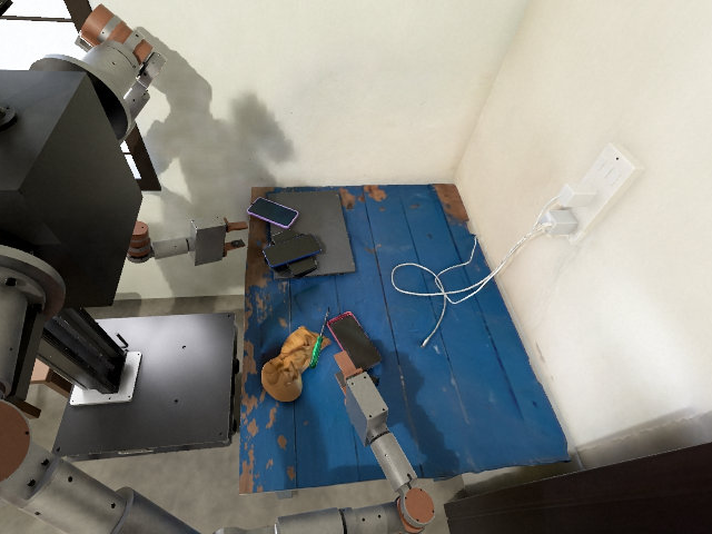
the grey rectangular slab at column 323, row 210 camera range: 1268 mm
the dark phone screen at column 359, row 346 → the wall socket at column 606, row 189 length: 657 mm
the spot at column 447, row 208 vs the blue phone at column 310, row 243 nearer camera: the blue phone at column 310, row 243
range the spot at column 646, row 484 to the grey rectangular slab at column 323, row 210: 1027 mm
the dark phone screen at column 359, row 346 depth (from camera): 991 mm
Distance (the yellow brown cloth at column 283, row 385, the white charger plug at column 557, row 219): 744 mm
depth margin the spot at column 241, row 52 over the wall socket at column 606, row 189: 207 mm
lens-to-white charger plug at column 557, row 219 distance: 853 mm
